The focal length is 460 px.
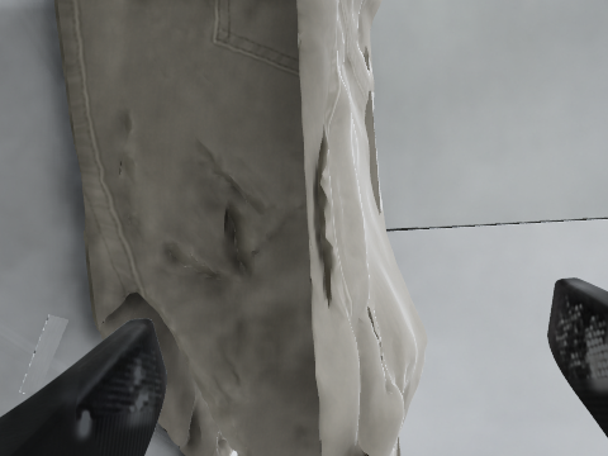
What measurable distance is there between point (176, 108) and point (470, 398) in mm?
432

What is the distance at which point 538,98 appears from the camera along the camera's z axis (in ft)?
1.314

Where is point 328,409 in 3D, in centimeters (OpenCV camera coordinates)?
(0.7, 4.8, 12.2)

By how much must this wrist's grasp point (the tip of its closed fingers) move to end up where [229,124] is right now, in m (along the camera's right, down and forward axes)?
(-0.048, -0.074, 0.102)

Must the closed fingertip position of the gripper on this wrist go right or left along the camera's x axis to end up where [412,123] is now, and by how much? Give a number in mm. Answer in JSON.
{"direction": "right", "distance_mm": 93}

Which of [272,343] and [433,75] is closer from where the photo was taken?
[272,343]

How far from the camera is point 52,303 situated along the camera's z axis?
21.2cm

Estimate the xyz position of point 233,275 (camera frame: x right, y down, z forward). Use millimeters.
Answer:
(-36, 24, 239)

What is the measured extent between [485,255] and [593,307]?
0.369 meters

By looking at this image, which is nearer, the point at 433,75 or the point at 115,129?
the point at 115,129

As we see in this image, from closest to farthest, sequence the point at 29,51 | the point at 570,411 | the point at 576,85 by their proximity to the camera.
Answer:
1. the point at 29,51
2. the point at 576,85
3. the point at 570,411

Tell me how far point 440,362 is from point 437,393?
0.038 metres

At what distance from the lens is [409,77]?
438mm

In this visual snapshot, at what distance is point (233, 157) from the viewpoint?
0.727 feet

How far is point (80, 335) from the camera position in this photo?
22.4cm

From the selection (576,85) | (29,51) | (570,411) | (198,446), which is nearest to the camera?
(29,51)

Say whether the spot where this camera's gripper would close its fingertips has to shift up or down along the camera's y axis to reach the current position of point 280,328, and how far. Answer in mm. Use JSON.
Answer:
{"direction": "down", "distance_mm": 26}

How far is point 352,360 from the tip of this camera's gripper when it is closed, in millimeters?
16

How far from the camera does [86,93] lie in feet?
0.693

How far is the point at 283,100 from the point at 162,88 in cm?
5.5

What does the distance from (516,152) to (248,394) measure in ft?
1.086

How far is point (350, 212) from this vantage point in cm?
13.8

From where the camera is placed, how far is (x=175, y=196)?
0.715ft

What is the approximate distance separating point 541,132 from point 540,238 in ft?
0.328

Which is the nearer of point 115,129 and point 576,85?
point 115,129

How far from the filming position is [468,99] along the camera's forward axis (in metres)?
0.422

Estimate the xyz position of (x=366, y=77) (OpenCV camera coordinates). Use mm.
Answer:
(30, -72, 218)
